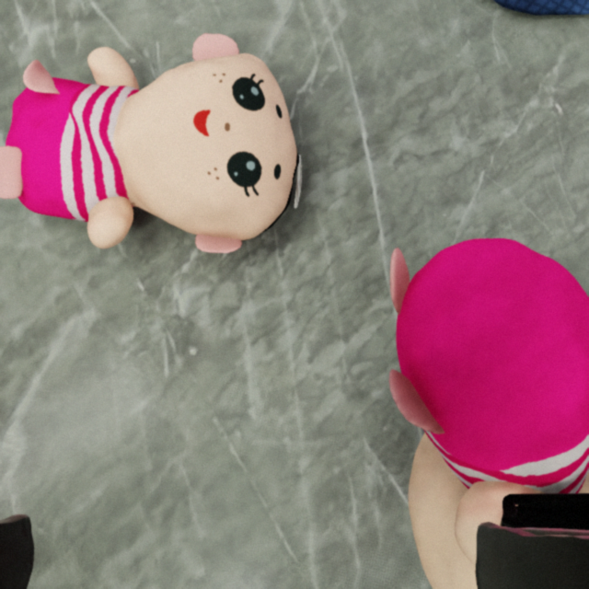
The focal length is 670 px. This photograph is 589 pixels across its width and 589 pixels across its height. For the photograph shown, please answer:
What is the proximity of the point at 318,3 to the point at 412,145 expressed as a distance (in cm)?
13.1

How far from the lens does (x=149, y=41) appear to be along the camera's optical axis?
1.590 ft

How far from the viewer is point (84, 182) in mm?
392

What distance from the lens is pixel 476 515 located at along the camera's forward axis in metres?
0.206

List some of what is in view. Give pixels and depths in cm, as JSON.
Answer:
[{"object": "doll stuffed toy", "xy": [244, 161], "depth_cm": 38.3}]

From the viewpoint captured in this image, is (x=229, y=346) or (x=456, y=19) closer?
(x=229, y=346)

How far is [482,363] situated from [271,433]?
0.257 metres

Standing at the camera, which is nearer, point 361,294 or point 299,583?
point 299,583

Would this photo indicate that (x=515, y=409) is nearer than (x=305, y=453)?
Yes

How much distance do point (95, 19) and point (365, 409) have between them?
33.5 cm

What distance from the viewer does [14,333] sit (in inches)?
16.94

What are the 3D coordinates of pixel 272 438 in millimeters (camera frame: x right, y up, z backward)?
(-14, -93, -436)

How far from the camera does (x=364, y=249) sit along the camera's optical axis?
471 mm

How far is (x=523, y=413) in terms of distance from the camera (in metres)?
0.197

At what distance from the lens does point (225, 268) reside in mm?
456

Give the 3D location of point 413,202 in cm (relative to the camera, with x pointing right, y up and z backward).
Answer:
(8.6, 6.6, -48.3)

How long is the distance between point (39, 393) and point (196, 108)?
20.4 cm

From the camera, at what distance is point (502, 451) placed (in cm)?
20.6
